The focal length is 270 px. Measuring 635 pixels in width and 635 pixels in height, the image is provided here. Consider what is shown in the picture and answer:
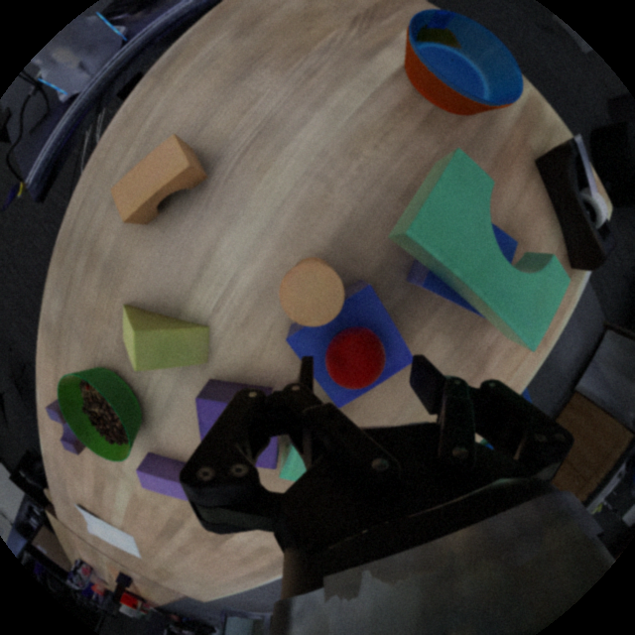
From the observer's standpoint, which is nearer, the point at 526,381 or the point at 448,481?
the point at 448,481

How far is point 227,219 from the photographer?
210mm

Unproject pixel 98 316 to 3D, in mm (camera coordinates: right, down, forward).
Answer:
(-245, -2, 227)

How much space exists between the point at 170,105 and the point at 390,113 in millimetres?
215

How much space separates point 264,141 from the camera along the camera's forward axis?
7.58 inches

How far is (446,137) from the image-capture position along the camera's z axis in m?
0.19

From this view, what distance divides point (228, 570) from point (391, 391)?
56.3cm

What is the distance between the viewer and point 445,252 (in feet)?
0.48

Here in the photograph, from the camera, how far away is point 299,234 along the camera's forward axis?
215mm

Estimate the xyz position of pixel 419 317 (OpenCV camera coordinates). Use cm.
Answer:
(9.5, 0.0, 23.5)

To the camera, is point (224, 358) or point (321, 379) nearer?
point (321, 379)

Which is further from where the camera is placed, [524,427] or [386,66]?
[386,66]

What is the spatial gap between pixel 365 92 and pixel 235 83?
12.3cm

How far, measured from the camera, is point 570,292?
0.23 m

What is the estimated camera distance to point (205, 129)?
186mm

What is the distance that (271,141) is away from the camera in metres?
0.19

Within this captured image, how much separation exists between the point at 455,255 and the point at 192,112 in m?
0.26
